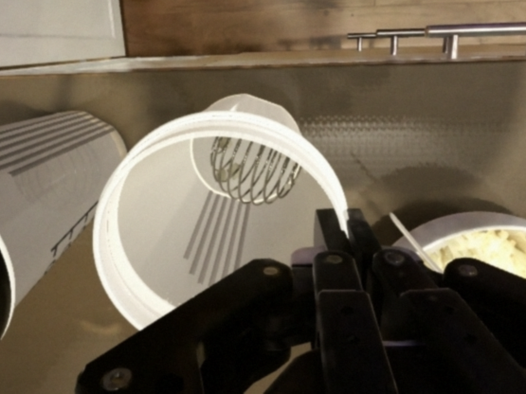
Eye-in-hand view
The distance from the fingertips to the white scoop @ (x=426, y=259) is 114 millimeters.
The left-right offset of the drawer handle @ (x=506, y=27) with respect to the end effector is 201 millimeters right.
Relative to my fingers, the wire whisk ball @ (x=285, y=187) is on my left.
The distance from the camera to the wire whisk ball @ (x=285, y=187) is 250 millimeters.
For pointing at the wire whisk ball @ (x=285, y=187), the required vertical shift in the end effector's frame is down.
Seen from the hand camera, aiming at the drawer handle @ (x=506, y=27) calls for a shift up.
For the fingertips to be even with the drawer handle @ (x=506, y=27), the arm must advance 271 millimeters.
